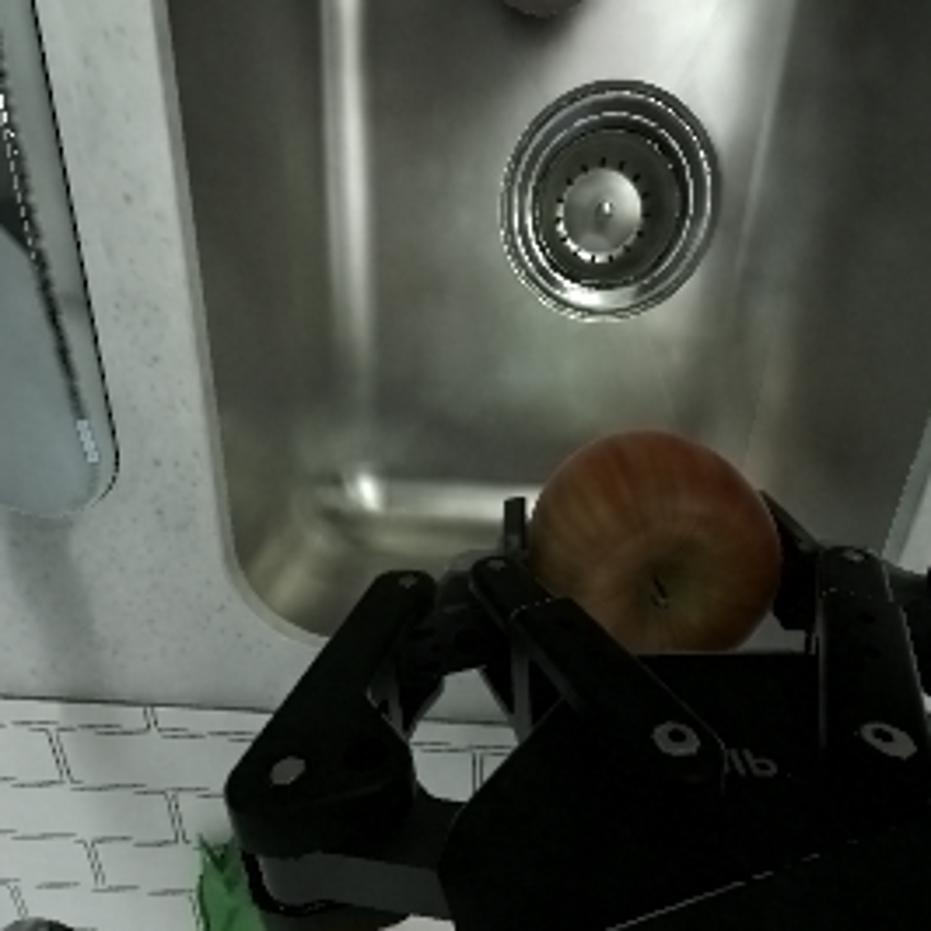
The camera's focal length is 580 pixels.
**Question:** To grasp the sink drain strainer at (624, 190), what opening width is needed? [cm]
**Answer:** 8.1 centimeters

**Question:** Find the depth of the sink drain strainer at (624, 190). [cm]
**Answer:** 34.1 centimeters

